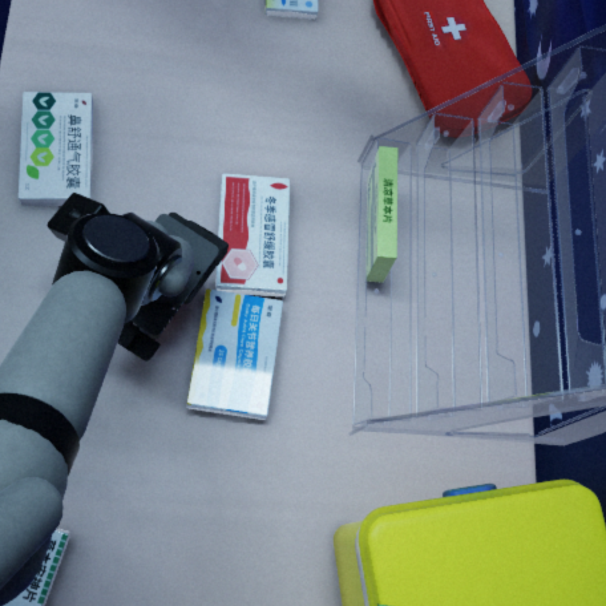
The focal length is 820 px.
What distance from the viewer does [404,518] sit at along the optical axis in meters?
0.677

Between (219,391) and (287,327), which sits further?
(287,327)

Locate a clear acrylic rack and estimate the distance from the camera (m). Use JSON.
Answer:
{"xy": [598, 307], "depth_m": 0.704}

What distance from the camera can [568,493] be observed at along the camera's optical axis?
704mm

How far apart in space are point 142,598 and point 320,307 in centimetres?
33.9

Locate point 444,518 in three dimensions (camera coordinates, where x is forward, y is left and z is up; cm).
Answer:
(68.2, -11.6, -17.7)

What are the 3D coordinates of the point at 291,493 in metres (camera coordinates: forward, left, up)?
(0.817, 0.011, -0.189)

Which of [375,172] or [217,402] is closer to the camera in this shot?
[217,402]

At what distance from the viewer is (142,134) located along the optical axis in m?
0.912

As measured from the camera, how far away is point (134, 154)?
90.3 centimetres

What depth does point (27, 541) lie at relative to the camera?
366 mm

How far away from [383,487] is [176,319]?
27.2 centimetres

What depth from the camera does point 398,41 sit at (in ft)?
3.189

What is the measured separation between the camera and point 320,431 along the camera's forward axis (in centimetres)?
84.0

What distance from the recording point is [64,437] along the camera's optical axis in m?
0.440

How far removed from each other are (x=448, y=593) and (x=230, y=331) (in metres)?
0.327

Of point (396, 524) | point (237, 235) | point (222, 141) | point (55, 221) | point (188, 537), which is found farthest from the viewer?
point (222, 141)

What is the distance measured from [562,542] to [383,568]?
0.154m
